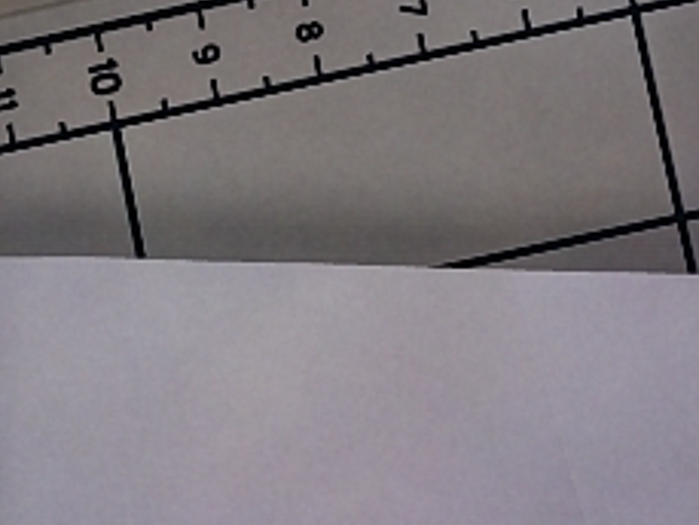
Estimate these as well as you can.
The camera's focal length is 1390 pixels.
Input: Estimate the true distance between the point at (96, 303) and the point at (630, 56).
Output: 5.5cm
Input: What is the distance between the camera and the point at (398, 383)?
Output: 12.6cm
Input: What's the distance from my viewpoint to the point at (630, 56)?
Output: 13.1cm
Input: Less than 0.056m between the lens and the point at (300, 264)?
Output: no
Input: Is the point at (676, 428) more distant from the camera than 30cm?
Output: no
